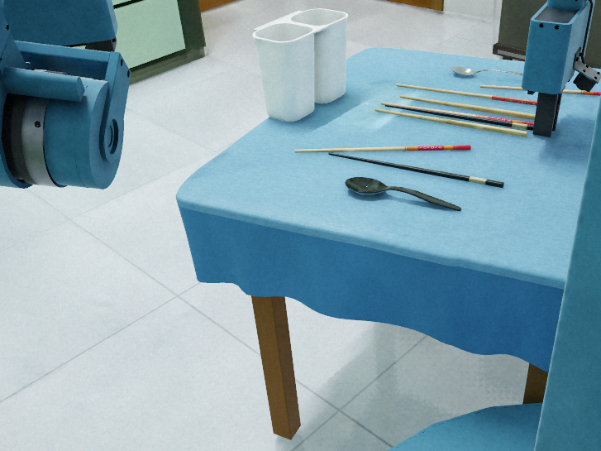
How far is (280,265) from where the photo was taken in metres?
0.83

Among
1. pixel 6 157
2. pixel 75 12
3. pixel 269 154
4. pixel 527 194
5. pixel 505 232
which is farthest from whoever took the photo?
pixel 269 154

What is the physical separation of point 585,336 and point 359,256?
0.39 m

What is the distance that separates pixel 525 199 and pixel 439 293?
15.4 cm

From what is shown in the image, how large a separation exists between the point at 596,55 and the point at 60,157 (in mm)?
2161

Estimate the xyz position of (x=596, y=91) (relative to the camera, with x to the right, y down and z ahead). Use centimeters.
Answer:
(44.1, -19.9, 100.0)

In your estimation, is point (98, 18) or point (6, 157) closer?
point (6, 157)

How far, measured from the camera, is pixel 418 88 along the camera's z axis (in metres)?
1.06

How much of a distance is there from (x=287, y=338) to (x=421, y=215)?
0.36 m

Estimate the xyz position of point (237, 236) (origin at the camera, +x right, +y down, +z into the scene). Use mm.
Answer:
(-76, 13, 821)

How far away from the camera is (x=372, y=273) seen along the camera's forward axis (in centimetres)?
76.1

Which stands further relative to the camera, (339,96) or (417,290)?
(339,96)

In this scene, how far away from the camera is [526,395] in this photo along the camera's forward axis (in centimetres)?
81.1

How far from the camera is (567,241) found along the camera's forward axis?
0.70 meters

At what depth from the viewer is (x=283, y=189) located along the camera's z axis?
0.83 metres

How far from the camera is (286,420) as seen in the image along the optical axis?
3.586 feet

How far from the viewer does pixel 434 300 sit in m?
0.74
